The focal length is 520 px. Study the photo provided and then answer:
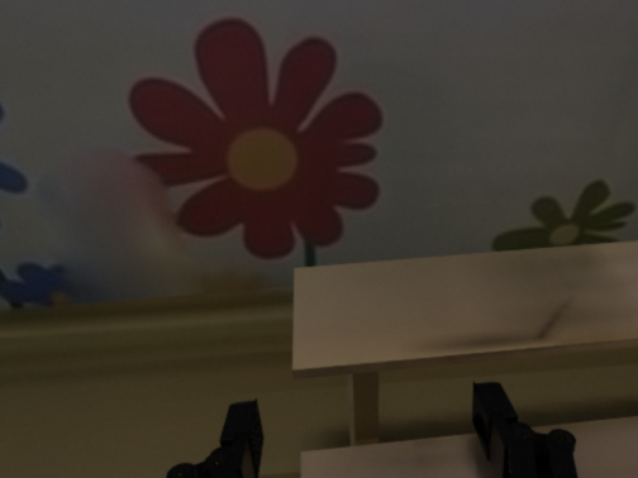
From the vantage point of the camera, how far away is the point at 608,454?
0.586 ft

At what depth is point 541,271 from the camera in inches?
7.82

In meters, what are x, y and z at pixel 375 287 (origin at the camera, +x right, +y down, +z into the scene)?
(0.022, 0.019, 0.198)

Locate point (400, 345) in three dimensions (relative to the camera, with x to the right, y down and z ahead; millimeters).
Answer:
(28, 36, 173)

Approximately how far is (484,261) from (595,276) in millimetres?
42

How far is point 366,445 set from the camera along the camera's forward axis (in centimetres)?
19.1

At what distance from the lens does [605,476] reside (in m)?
0.172

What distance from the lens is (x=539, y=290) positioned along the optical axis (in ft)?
0.622

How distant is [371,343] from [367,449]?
1.76 inches

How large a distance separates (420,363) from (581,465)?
0.234 ft

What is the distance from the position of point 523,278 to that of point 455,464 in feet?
0.241

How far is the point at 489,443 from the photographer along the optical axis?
0.510 feet

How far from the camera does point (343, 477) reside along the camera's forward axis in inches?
7.15

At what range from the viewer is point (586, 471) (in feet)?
0.572

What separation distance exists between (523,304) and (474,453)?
2.25 inches

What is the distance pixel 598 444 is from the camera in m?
0.182

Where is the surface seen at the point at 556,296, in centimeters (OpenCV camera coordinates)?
(8.8, 2.1, 18.6)

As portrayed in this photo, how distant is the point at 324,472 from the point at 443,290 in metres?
0.079
